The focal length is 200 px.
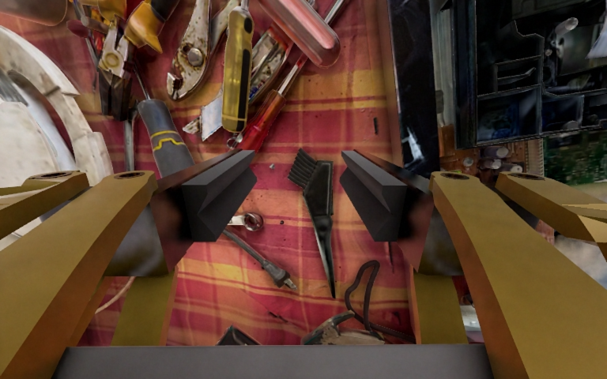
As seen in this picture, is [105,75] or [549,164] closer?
[549,164]

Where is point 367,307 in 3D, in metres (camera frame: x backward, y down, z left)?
(-0.200, 0.117, -0.064)

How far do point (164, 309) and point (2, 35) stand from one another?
0.329 meters

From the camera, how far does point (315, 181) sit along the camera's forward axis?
0.199 m

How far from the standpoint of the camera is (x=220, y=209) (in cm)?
7.6

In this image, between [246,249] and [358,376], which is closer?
[358,376]

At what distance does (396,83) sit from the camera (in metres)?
0.143

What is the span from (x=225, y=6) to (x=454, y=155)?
0.779 feet

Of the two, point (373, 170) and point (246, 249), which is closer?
point (373, 170)

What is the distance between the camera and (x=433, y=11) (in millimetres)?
150

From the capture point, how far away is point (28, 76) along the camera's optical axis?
0.188m

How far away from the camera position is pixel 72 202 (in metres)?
0.034

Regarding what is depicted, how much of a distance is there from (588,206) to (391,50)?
5.76 inches

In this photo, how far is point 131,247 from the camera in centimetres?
5.1

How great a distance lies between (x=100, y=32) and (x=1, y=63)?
0.090 meters

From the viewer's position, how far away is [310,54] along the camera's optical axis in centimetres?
15.5

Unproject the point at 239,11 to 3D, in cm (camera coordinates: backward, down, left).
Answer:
(-15.0, -13.2, 4.7)
